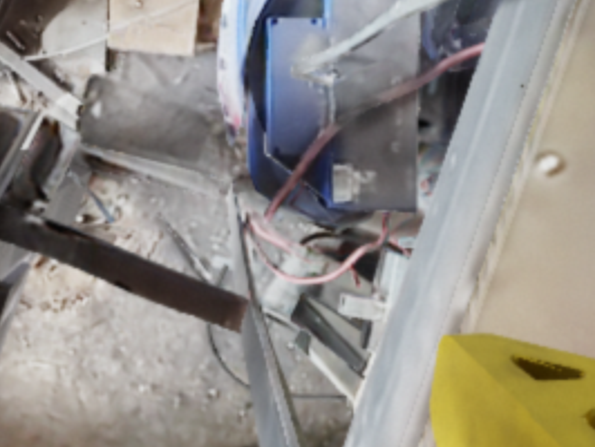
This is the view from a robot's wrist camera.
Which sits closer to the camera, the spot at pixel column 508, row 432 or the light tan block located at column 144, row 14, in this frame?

spot at pixel column 508, row 432

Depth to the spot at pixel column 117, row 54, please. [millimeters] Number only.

1070

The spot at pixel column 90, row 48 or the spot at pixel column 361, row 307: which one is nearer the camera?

spot at pixel column 361, row 307

